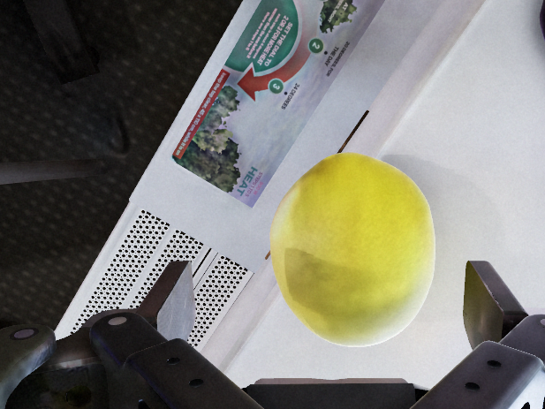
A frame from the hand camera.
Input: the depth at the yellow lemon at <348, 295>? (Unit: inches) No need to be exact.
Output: 8in.
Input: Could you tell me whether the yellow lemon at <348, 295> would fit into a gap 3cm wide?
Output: No.
